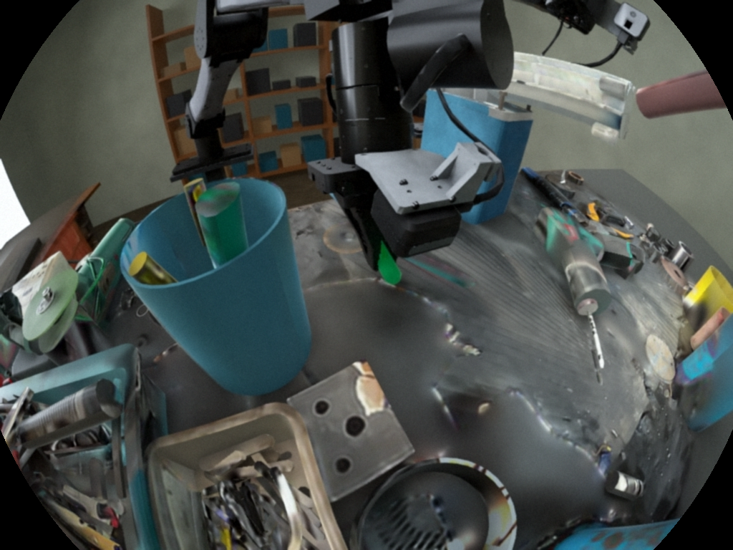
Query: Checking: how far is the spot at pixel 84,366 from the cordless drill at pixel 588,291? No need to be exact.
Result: approximately 47 centimeters
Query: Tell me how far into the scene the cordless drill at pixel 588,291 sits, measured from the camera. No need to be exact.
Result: approximately 22 centimeters
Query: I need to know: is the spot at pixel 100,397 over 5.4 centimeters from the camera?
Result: yes
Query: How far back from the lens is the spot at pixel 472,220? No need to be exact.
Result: approximately 36 centimeters
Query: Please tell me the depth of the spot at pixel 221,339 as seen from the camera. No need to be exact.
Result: approximately 13 centimeters
